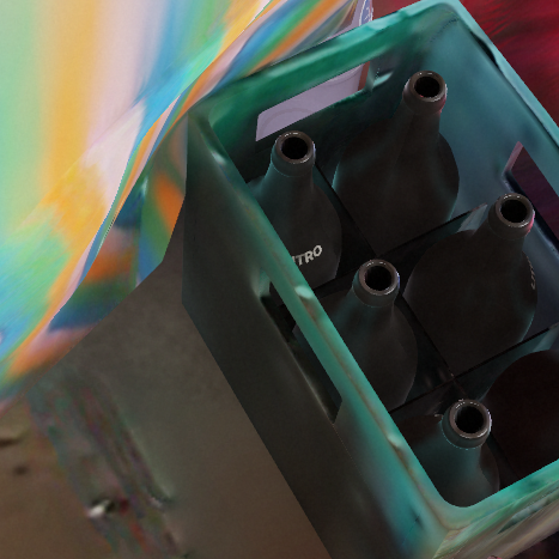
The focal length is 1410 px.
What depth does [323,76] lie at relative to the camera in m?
0.937

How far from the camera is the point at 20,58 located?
0.422 metres

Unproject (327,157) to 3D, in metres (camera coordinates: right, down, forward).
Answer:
(0.036, -0.091, 1.055)

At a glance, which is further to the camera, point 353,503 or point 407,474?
point 353,503

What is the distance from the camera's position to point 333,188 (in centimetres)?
104.5

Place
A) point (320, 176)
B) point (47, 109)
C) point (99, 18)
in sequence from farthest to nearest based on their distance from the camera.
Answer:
point (320, 176), point (47, 109), point (99, 18)

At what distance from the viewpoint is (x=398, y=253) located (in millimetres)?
1006

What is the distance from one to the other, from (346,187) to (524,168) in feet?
0.714

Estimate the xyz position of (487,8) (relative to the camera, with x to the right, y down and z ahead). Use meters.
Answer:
(0.166, -0.215, 1.126)

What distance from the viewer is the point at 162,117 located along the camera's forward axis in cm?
70.0

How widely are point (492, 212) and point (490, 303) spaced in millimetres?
85

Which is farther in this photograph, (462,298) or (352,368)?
(462,298)

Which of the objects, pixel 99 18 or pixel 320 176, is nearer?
pixel 99 18

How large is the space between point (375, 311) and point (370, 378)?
72 millimetres

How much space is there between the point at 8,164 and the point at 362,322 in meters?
0.434

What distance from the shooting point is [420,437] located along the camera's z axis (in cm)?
88.9

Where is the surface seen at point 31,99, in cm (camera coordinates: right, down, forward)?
(-8.0, -5.8, 45.2)

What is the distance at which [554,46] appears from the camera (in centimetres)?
104.4

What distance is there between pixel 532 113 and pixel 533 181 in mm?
262

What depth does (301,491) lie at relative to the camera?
1.067 m

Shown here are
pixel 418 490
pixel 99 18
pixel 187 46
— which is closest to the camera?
pixel 99 18

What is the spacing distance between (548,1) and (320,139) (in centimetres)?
19.4

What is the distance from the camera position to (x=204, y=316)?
110.3 centimetres
